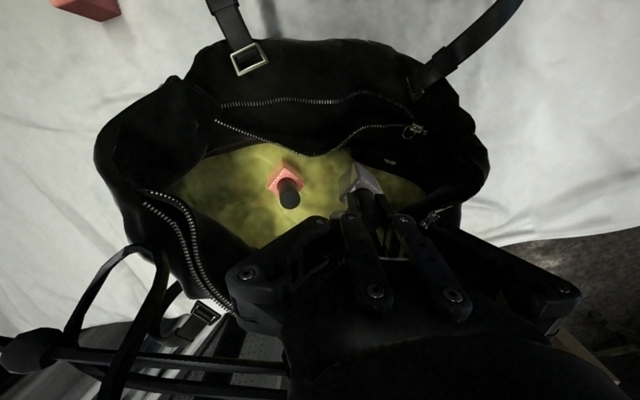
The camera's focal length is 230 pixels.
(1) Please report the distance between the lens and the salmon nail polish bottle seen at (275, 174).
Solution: 22.0 cm
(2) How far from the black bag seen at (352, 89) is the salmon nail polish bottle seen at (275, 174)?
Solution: 10.4 cm
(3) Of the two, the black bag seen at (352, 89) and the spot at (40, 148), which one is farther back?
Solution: the spot at (40, 148)
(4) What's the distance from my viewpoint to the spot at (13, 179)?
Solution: 30.3 cm
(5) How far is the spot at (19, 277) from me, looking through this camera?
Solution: 37.7 cm
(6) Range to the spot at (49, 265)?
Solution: 36.5 cm
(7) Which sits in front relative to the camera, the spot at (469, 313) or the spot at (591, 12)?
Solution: the spot at (469, 313)
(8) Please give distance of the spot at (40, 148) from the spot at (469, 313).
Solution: 46.5 cm
